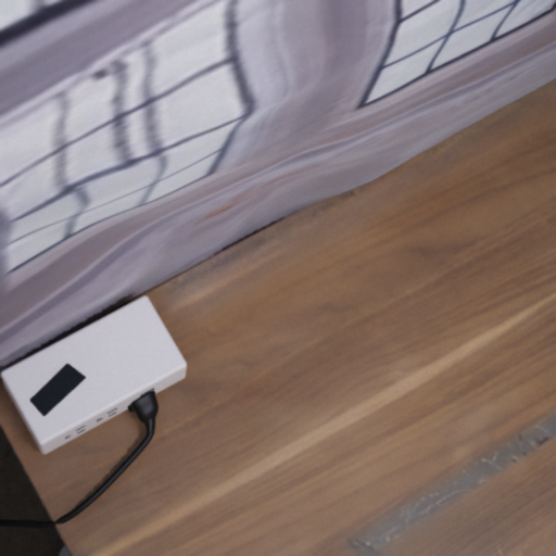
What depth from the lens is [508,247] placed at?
4.725 ft

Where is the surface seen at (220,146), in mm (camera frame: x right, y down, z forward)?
(-37, -86, 1034)

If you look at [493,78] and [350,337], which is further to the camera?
[350,337]

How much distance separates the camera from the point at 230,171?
1.14 meters

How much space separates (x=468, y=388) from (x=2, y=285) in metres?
0.46

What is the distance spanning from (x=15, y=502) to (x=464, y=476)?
98.4cm

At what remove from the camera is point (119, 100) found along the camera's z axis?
0.88 m

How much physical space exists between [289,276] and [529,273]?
0.713 ft

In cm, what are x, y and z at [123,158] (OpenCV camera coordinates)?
(-9.3, -7.2, 96.0)

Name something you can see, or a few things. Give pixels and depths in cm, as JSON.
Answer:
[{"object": "white box", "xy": [93, 364], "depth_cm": 132.6}]

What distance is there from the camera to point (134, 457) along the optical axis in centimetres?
133.8

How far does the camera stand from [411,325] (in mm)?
1410

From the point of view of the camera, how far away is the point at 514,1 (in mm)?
1086

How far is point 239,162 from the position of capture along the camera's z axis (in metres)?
1.12

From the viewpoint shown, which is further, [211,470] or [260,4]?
[211,470]

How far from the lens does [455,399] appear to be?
4.577 feet

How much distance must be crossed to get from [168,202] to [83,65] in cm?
34.5

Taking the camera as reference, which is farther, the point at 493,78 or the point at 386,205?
the point at 386,205
